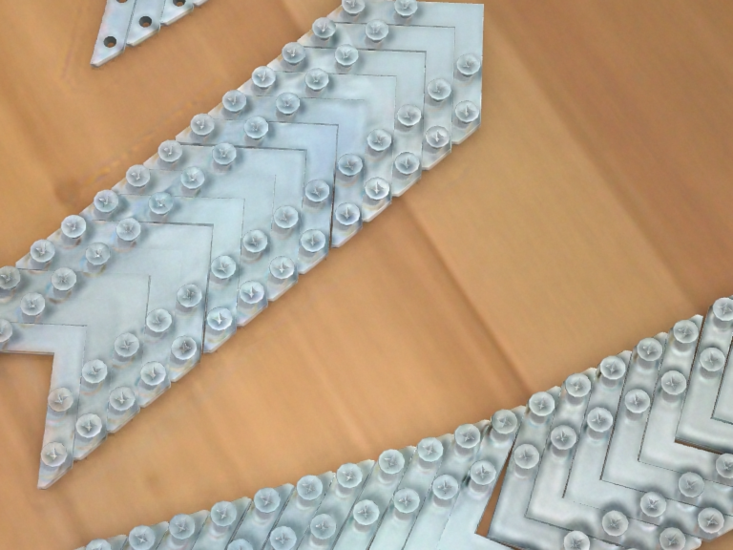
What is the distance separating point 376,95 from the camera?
49.0cm

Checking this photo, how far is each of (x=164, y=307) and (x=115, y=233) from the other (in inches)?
0.96

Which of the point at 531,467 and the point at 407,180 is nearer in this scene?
the point at 531,467

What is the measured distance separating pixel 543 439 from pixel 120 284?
11.2 cm

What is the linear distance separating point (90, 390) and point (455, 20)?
139 mm

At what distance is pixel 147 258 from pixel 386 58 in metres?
0.084

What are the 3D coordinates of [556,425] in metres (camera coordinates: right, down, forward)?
(0.046, 0.037, 0.454)

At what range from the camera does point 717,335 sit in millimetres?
464

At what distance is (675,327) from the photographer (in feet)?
1.511

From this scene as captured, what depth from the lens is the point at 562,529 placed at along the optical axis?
0.444 meters

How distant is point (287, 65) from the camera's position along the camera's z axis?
19.44 inches

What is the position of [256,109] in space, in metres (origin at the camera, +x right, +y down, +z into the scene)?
(-0.029, -0.043, 0.488)

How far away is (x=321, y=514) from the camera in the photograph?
44.2 centimetres

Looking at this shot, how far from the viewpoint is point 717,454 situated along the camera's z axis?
0.452m

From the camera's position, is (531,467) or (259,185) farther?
(259,185)

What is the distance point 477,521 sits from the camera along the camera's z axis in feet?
1.460
